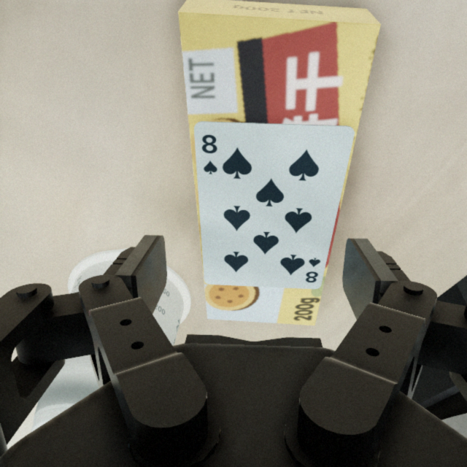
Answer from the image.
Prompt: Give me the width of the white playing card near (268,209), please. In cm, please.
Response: 5.7 centimetres.

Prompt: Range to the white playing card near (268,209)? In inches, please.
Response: 6.4 inches.

